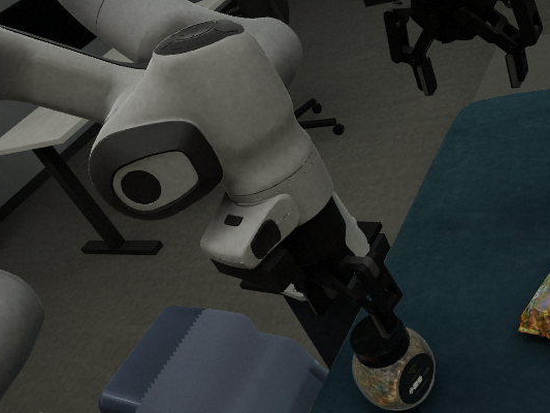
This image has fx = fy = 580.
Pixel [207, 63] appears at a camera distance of 16.9 inches.
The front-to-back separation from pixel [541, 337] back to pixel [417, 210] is 11.3 inches.
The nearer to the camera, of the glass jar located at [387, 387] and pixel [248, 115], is pixel [248, 115].
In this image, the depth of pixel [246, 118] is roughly 17.7 inches.
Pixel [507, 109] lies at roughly 42.6 inches from the camera.
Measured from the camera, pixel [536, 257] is 30.7 inches away.
